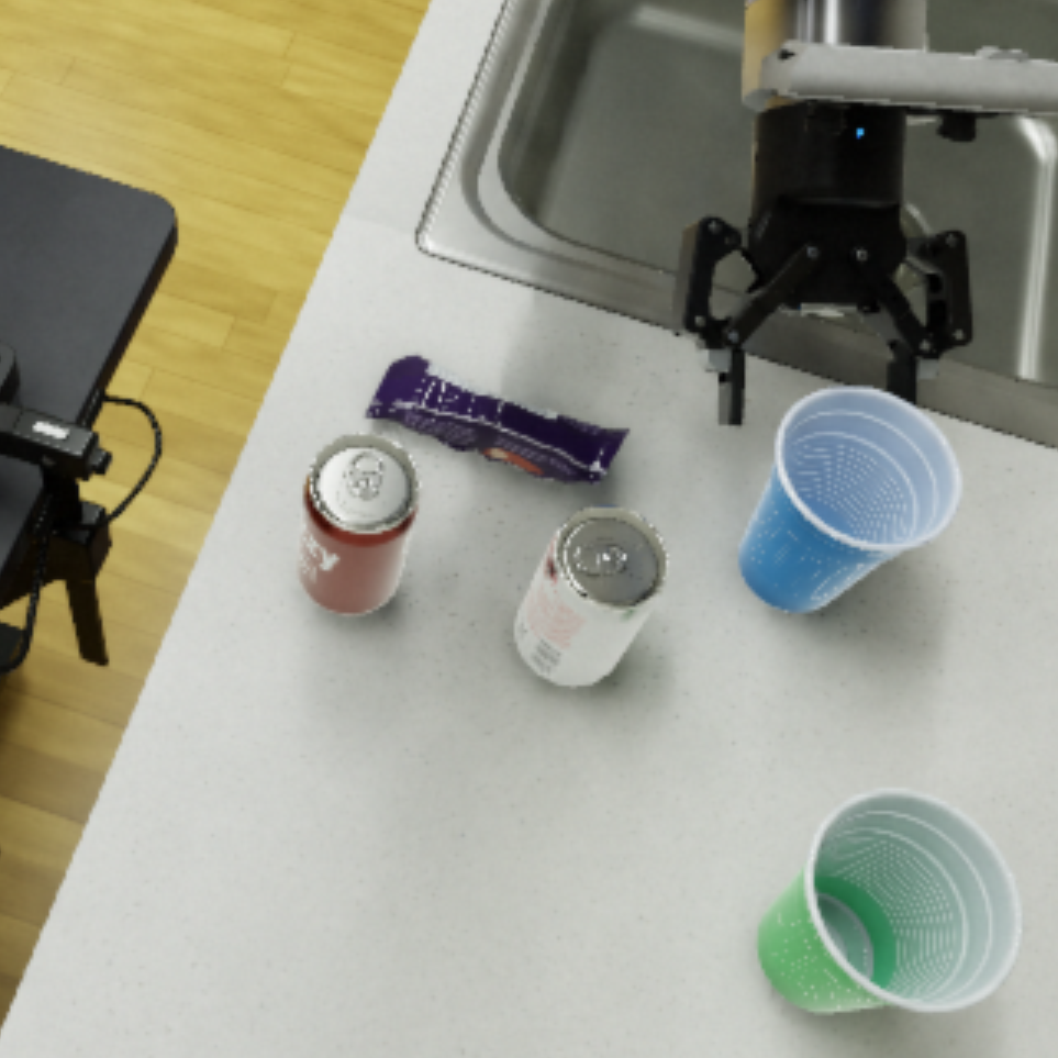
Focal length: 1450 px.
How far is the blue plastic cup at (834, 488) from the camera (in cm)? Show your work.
True size: about 12.3 cm
Opposite edges: (738, 546), (936, 428)
Size in the image = sqrt((936 - 738)^2 + (546 - 428)^2) = 230 px
Depth = focal length * true size / size in the image = 1450 * 12.3 / 230 = 77.5 cm
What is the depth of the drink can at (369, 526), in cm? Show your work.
True size: about 5.3 cm
Opposite edges: (303, 511), (411, 537)
Size in the image = sqrt((411 - 303)^2 + (537 - 511)^2) = 111 px
Depth = focal length * true size / size in the image = 1450 * 5.3 / 111 = 69.2 cm
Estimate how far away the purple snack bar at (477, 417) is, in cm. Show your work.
True size: about 13.8 cm
Opposite edges: (379, 383), (609, 463)
Size in the image = sqrt((609 - 379)^2 + (463 - 383)^2) = 244 px
Depth = focal length * true size / size in the image = 1450 * 13.8 / 244 = 82.0 cm
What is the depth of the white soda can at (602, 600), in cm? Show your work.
True size: about 5.5 cm
Opposite edges: (537, 568), (642, 621)
Size in the image = sqrt((642 - 537)^2 + (621 - 568)^2) = 118 px
Depth = focal length * true size / size in the image = 1450 * 5.5 / 118 = 67.6 cm
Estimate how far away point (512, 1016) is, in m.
0.670
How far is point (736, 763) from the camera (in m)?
0.740
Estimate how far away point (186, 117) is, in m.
2.050
